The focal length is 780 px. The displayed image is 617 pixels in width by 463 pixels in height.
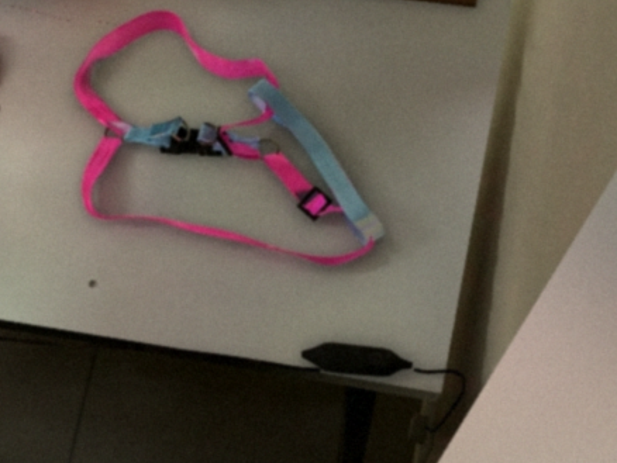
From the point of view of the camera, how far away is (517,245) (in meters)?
0.593

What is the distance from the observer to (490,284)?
71.1cm

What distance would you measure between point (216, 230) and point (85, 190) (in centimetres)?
12.4

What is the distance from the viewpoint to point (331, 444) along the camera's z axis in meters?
1.341

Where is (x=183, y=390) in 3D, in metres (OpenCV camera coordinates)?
(-0.225, 0.287, 1.395)

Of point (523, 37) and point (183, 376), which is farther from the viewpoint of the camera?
point (183, 376)

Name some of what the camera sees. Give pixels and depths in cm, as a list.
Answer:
- black inline cord switch (343, 355): 62.7 cm

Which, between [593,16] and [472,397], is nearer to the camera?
[593,16]

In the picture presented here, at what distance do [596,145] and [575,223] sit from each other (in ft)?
0.137

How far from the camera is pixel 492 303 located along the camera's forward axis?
677 millimetres

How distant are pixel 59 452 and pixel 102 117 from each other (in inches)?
31.89

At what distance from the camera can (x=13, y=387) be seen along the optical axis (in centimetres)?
140.6

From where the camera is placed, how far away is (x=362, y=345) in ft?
2.087

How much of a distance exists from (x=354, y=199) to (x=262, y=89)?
14.6 centimetres

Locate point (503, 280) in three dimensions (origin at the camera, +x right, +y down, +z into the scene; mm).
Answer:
(161, 41, 633)

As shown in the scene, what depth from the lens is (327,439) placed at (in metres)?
1.345

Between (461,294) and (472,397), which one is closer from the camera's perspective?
(472,397)

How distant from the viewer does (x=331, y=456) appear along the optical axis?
1330 mm
